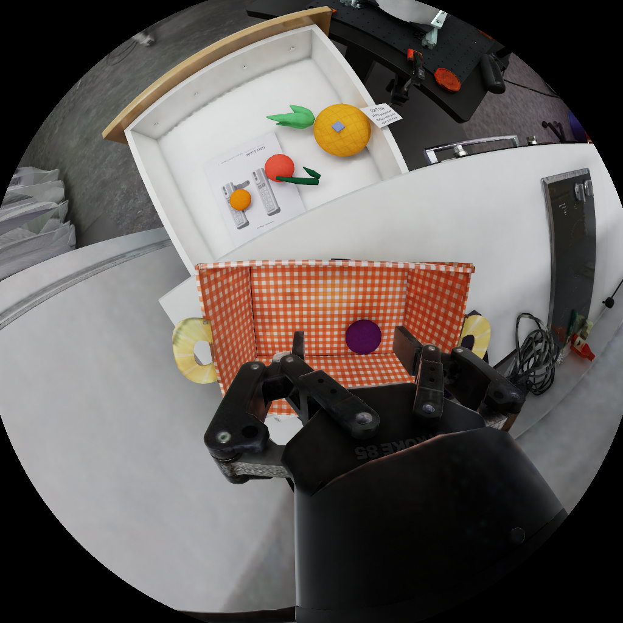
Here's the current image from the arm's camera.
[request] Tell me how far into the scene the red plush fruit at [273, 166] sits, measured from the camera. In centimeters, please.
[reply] 31.3 cm
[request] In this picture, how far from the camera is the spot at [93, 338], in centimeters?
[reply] 20.9 cm
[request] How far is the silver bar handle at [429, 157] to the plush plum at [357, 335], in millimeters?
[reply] 530 mm
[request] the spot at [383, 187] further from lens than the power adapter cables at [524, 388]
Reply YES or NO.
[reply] NO
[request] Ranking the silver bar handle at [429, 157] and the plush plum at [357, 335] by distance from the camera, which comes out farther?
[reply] The silver bar handle
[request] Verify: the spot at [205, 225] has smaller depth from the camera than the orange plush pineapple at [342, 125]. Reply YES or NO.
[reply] NO
